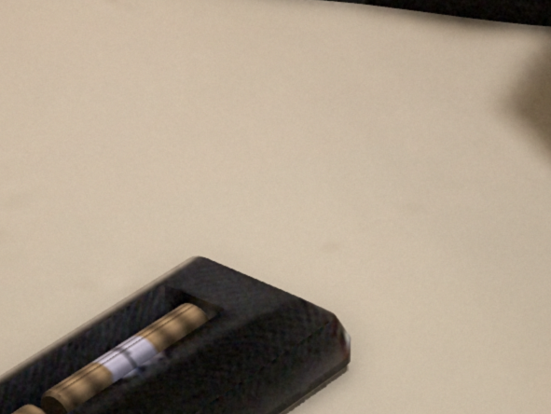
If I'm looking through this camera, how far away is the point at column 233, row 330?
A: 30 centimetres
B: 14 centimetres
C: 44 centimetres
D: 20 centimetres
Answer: C
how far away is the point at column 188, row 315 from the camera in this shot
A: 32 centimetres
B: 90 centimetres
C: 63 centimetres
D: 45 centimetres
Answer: D
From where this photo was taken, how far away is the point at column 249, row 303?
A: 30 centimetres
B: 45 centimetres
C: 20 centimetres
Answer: B
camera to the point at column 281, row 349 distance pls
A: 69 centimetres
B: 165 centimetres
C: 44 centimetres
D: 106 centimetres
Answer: C
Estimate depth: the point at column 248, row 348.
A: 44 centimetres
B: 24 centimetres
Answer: A
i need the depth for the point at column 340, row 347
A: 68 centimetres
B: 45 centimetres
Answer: B
